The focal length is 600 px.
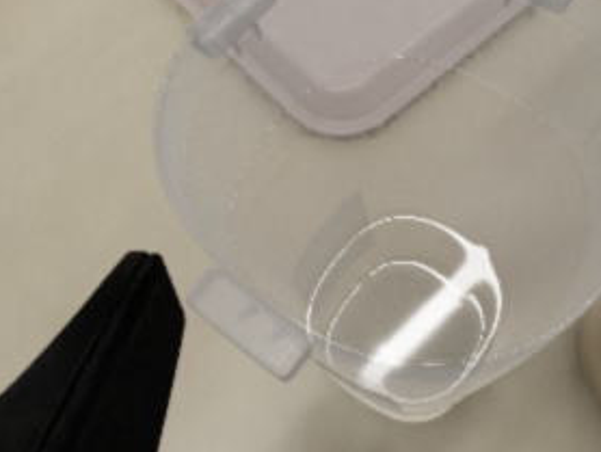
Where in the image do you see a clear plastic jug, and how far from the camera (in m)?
[362,200], 0.200 m

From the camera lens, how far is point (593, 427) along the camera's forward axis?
211 mm

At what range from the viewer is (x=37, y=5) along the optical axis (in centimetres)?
35.0

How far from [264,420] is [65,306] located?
0.105 m

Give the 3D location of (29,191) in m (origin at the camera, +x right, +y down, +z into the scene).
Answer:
(-0.142, -0.013, 0.293)

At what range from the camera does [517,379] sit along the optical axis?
0.737 ft

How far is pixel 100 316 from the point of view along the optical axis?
3.99 inches

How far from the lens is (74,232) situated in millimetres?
280

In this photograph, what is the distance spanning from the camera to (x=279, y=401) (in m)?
0.237

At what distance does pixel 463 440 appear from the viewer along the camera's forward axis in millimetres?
219

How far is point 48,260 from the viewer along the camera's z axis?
27.6cm

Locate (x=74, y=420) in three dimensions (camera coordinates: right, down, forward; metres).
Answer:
(-0.034, 0.030, 0.084)
